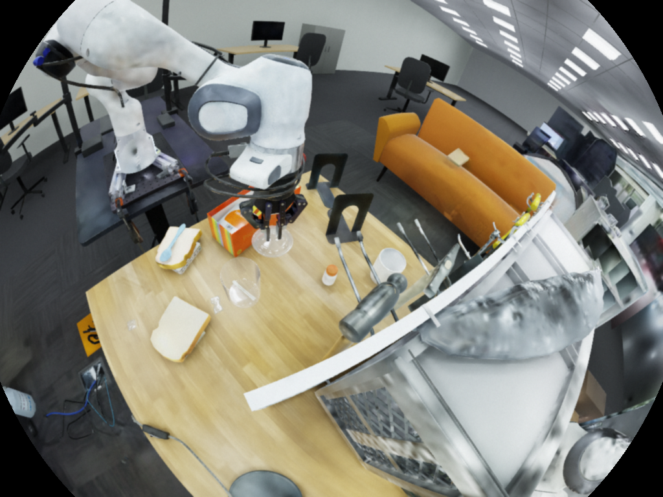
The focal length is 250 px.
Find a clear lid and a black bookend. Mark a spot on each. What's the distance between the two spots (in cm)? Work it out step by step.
Clear lid: pixel (282, 248), depth ~ 51.9 cm
Black bookend: pixel (335, 218), depth ~ 69.6 cm
Offset in the image plane ~ 14.5 cm
Depth offset = 69.6 - 51.9 = 17.7 cm
Total distance = sqrt(offset in the image plane**2 + depth offset**2) = sqrt(14.5**2 + 17.7**2) = 22.9 cm
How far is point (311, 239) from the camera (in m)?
0.72
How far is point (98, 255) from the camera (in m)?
1.19
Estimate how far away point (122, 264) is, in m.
1.22
